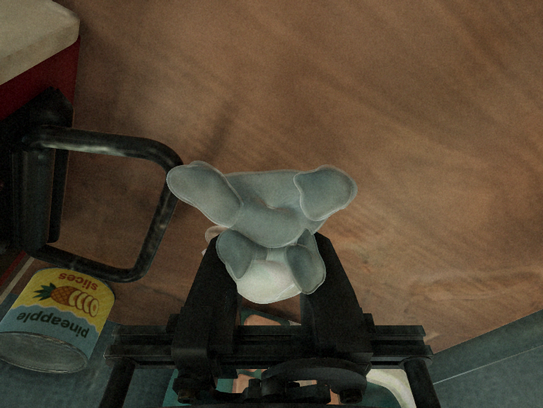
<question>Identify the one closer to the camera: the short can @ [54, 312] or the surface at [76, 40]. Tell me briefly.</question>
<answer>The surface at [76, 40].</answer>
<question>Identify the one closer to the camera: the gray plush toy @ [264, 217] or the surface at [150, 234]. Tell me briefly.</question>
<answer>The gray plush toy @ [264, 217].</answer>
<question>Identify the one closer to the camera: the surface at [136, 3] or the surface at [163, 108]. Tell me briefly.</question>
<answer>The surface at [136, 3].</answer>
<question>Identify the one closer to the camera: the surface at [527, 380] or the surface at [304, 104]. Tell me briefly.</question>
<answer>The surface at [304, 104].</answer>
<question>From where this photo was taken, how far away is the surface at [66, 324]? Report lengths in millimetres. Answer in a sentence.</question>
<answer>The surface at [66, 324] sits about 211 mm away.</answer>
